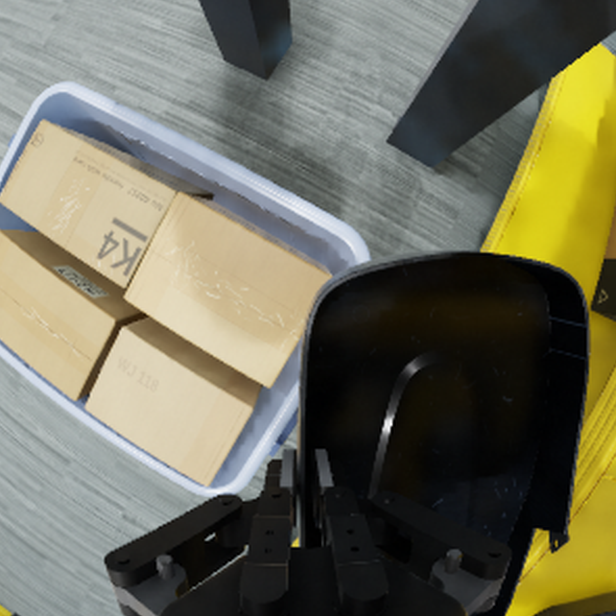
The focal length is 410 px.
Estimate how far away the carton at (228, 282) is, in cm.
53.9
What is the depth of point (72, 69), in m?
1.060
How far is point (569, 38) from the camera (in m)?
0.345
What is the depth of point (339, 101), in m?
1.031
